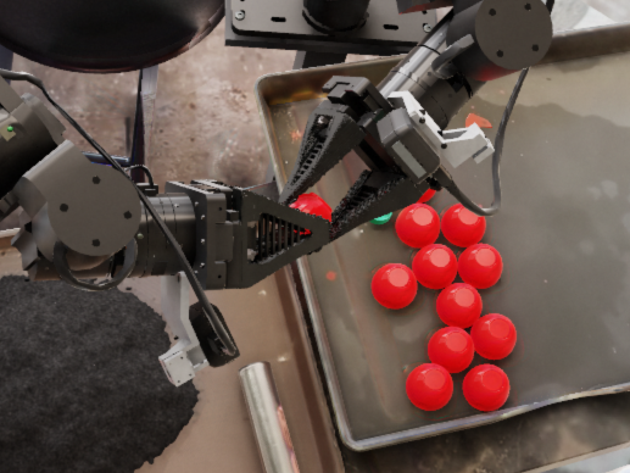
Please determine how far apart the point at column 172, row 462 and the point at column 194, row 415 are. Measure in inches.
About 1.8 inches.

How far off is the point at column 251, row 27 from whoever took this picture, in inches?
About 48.9 inches.

Where along the depth axis is the point at column 572, row 405, counting from the camera, in inches?
About 45.5 inches.

How far back from the lens is the point at column 172, row 462, in inches?
About 42.6 inches.

Give me the direct distance from the point at column 573, row 49 to the point at column 251, row 27. Measure in inches.
About 12.6 inches.

Need depth of the point at column 194, row 415 from the camera. Measure in inches.
About 43.3 inches.

So how far away from us is the point at column 561, row 139 in this picture, in inches?
About 49.4 inches.

